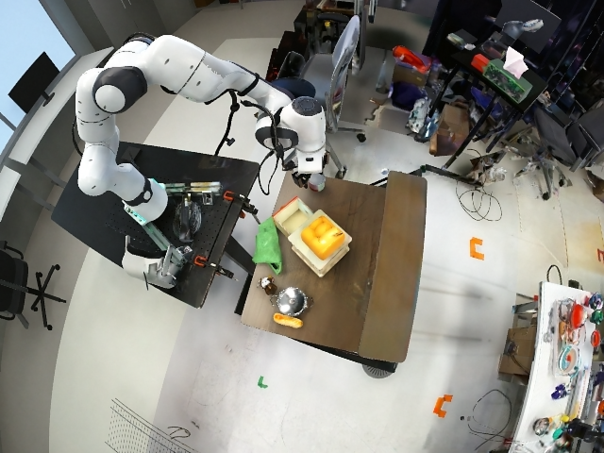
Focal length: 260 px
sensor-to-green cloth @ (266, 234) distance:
959 millimeters
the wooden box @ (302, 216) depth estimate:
975 millimeters
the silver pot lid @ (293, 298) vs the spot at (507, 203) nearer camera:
the silver pot lid @ (293, 298)
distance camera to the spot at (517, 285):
1414 millimeters
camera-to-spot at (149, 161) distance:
1096 millimeters
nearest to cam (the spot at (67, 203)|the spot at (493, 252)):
the spot at (67, 203)
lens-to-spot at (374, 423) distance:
1228 millimeters
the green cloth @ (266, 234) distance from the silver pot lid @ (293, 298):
257 millimeters
